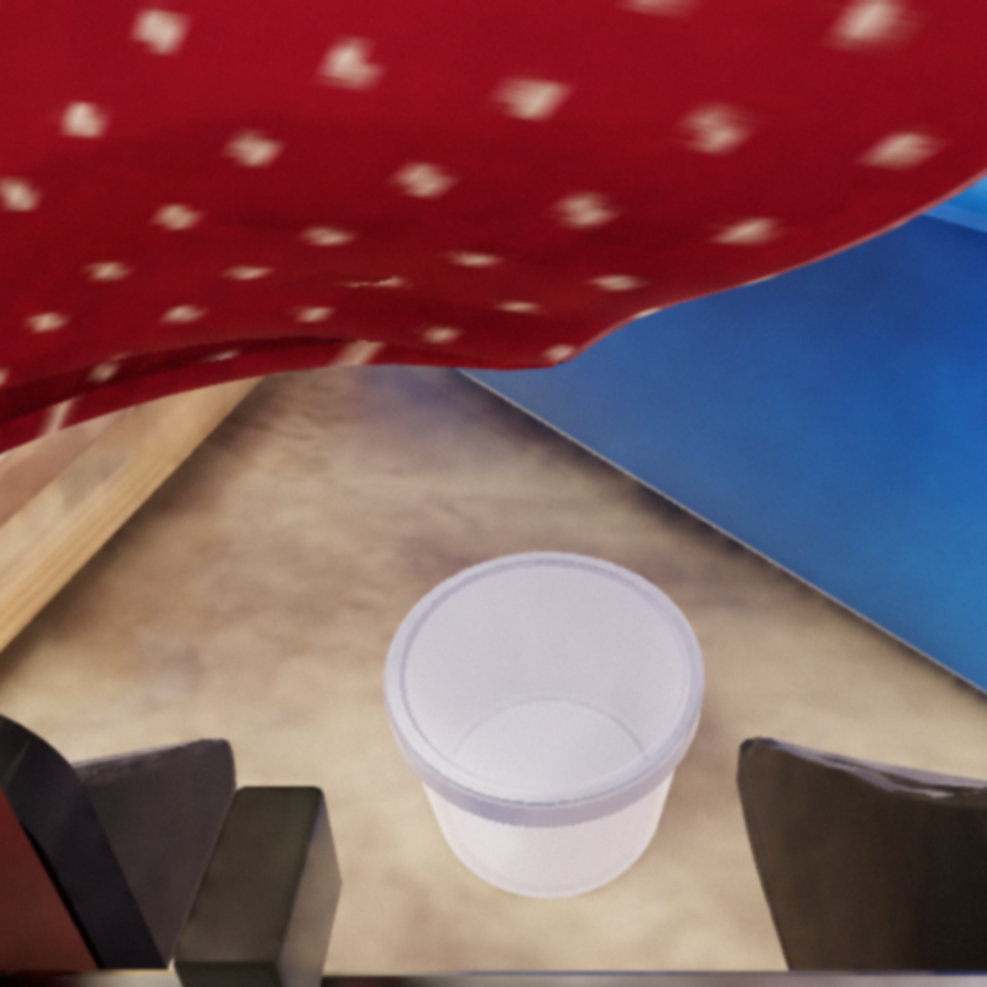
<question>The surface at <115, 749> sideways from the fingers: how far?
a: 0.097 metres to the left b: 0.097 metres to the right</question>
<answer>a</answer>
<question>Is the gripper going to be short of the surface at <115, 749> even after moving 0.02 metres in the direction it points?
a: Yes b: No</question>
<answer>a</answer>
